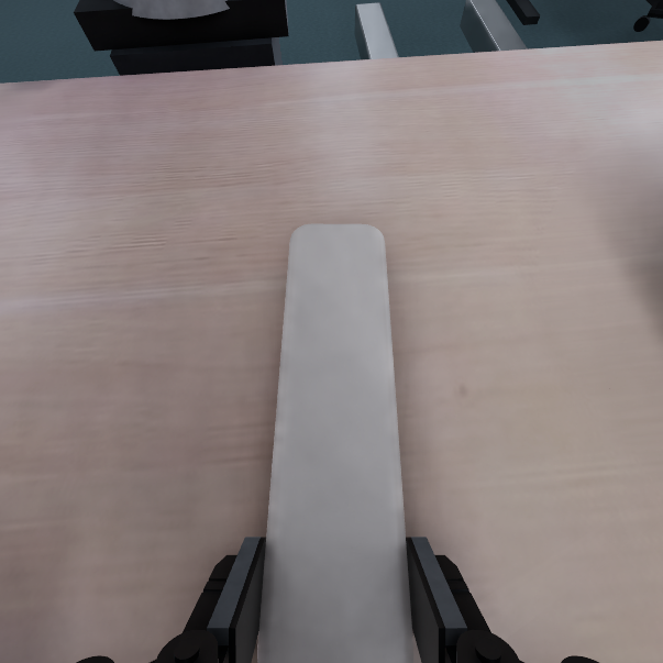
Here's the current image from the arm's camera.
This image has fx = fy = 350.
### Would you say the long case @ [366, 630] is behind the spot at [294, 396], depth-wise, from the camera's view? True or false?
false

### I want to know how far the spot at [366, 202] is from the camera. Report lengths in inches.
8.4 inches.

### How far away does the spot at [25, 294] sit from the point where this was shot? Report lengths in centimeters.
Maybe 18.9 centimeters.

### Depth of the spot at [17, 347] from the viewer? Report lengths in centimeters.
I'd estimate 17.5 centimeters.

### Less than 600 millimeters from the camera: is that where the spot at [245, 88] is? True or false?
true

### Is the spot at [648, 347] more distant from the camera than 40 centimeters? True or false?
false

